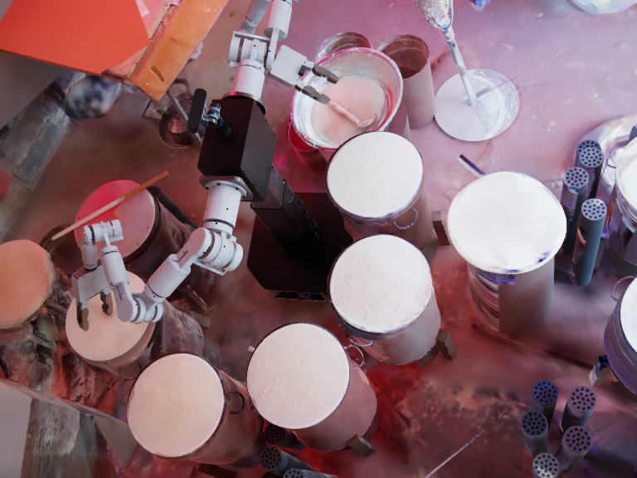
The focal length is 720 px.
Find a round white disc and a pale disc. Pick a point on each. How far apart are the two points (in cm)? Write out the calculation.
Round white disc: at (399, 290), depth: about 268.5 cm
Pale disc: at (296, 387), depth: about 263.5 cm
Offset in the image plane: about 52.0 cm
Depth offset = 268.5 - 263.5 = 5.0 cm
Straight-line distance = sqrt(offset in the image plane^2 + depth offset^2) = sqrt(52.0^2 + 5.0^2) = 52.2 cm
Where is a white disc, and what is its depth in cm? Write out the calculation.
Pixel: (381, 182)
Opposite edges: (327, 174), (422, 174)
Size in pixels = 422 - 327 = 95 px
Actual size: about 38.6 cm
Distance from the camera = focal length * actual size / size in pixels = 720 * 38.6 / 95 = 292.5 cm
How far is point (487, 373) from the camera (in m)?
3.283
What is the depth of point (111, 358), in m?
2.872
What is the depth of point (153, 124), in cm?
431.2
